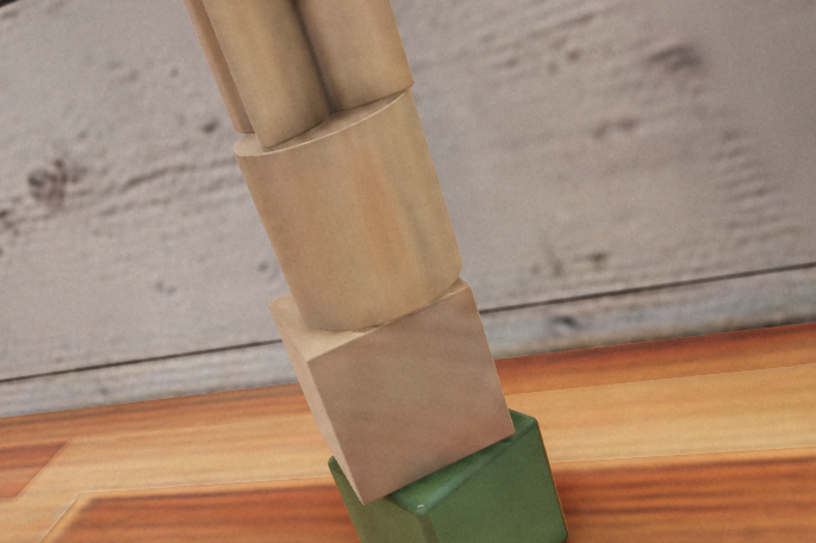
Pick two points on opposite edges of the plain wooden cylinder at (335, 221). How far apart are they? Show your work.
Actual span ≈ 2.8 cm
Edge pixels: (270, 241), (441, 190)
Span in pixels = sqrt((441 - 270)^2 + (241 - 190)^2) = 178 px
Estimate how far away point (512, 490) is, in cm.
15.4
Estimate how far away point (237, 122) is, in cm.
13.9
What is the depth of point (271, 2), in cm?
11.8
